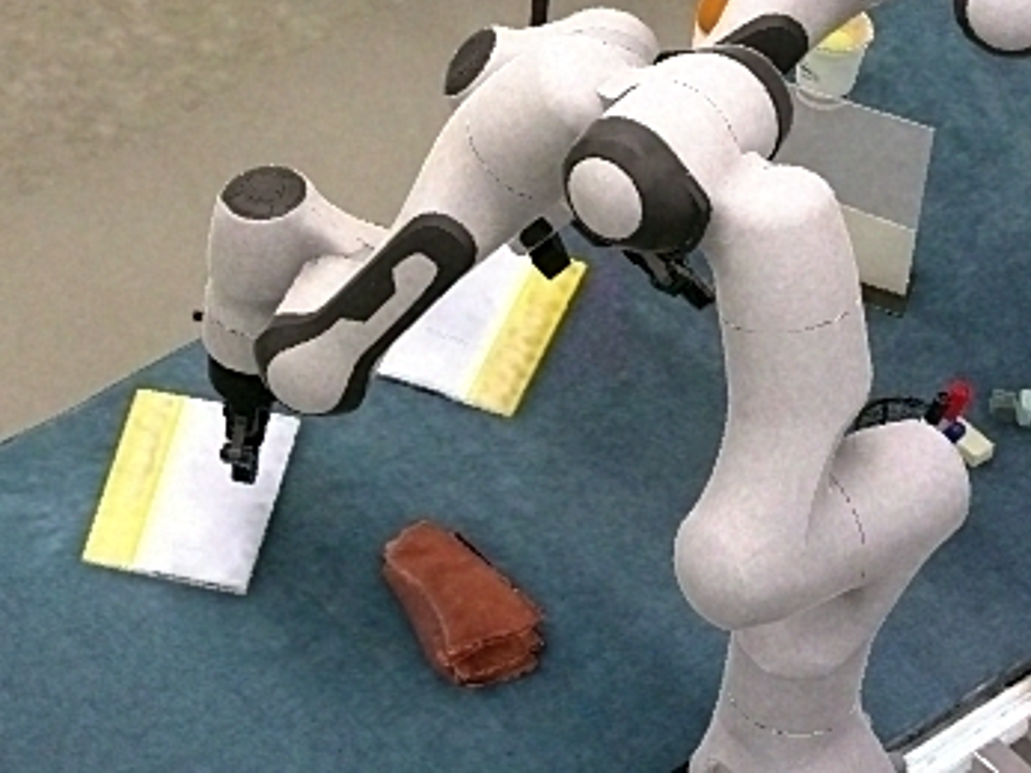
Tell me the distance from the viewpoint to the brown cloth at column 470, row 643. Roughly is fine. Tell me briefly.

Approximately 4.2 meters.

